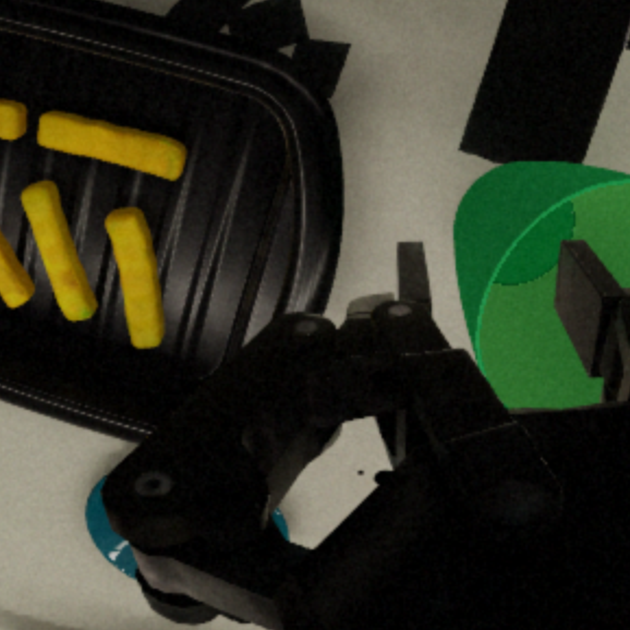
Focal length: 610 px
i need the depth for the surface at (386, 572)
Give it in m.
0.069 m

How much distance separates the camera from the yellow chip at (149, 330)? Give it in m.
0.221 m

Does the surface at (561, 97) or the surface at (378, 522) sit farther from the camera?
the surface at (561, 97)

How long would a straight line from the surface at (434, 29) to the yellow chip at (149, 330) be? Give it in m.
0.149 m

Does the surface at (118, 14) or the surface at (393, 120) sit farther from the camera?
the surface at (393, 120)

